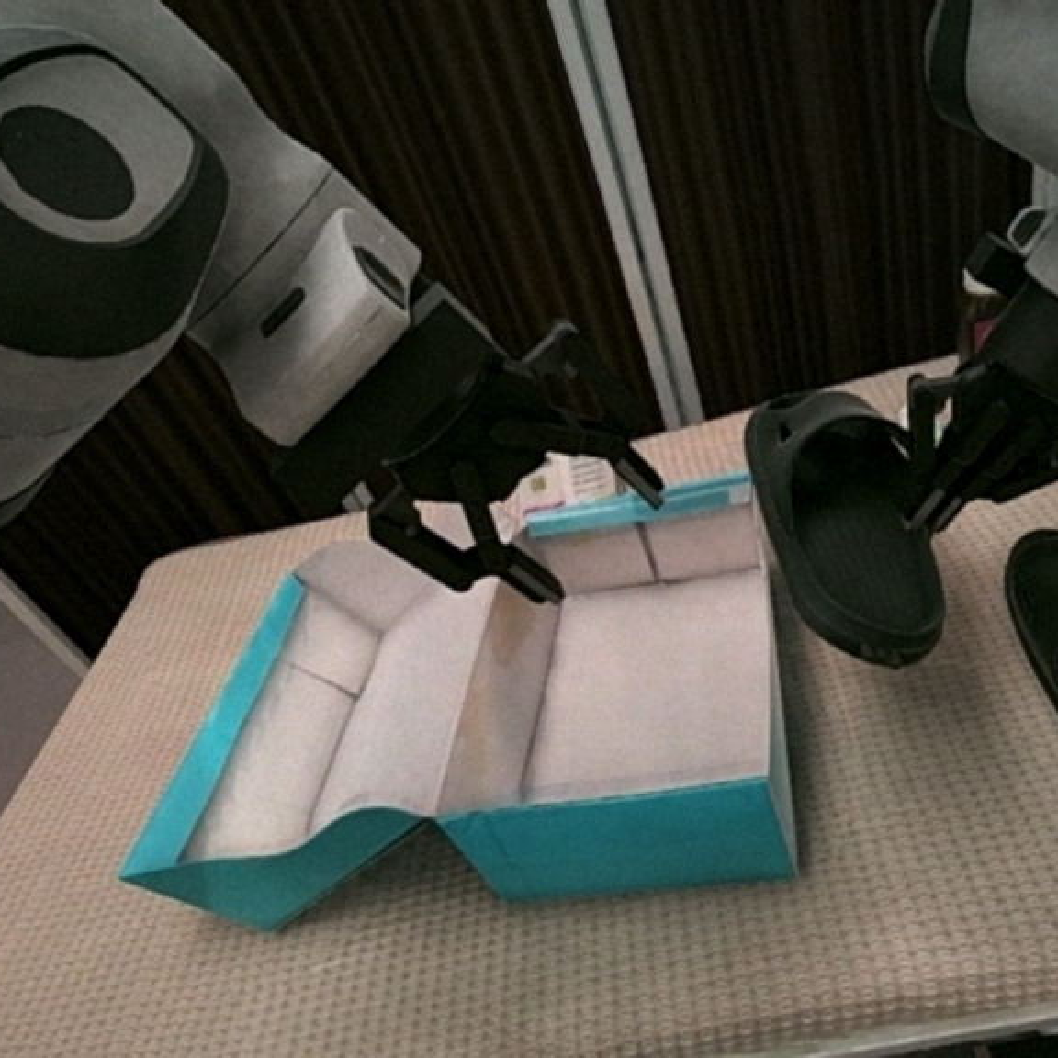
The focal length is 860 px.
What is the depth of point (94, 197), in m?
0.231
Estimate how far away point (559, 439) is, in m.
0.407
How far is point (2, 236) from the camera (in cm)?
21.2
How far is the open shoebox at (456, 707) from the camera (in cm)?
68.9
